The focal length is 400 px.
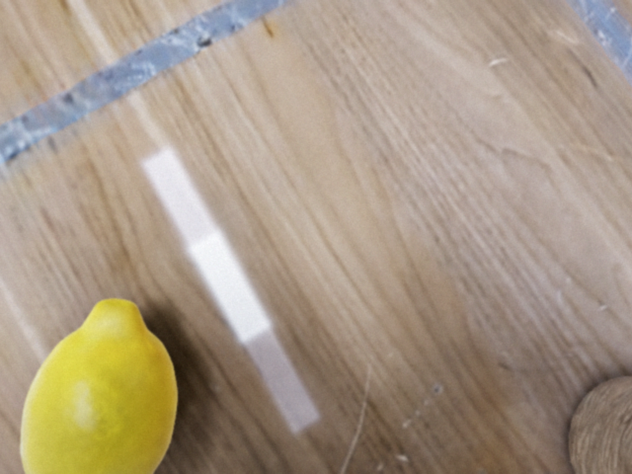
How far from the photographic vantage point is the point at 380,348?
0.679 feet

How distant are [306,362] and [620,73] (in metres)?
0.233

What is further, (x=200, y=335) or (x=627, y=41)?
(x=627, y=41)

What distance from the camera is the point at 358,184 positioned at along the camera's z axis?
21.6 centimetres

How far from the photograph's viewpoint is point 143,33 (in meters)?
0.222

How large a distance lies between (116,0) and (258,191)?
0.446ft

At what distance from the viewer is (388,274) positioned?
211mm

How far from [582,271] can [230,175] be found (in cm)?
19.2

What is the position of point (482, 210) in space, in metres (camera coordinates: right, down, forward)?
(0.088, -0.014, 0.216)

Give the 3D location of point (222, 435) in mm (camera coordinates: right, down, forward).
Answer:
(-47, 100, 201)

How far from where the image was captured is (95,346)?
157mm

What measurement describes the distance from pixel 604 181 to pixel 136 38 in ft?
0.877

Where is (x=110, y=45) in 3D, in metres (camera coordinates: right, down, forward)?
(-0.114, -0.106, 0.221)

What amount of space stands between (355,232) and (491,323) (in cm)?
8.4

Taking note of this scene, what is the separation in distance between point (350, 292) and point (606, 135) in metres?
0.164

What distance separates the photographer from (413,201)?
21.5 centimetres

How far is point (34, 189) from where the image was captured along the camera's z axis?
21.2 centimetres

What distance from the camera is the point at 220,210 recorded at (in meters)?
0.213

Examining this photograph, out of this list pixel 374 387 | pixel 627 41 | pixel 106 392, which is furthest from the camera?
pixel 627 41

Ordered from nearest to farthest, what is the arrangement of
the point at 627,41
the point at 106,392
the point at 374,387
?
1. the point at 106,392
2. the point at 374,387
3. the point at 627,41

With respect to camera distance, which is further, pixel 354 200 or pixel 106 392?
pixel 354 200

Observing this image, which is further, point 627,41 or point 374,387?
point 627,41

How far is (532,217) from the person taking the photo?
0.708 feet
